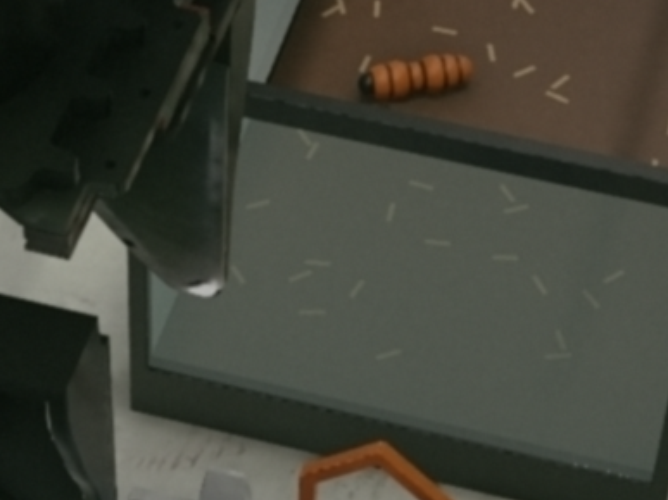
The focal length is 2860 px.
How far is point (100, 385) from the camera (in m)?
0.554
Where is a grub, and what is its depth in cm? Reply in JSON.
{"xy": [453, 68], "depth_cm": 81.6}
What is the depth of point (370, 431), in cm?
74.4
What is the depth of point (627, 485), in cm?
72.9
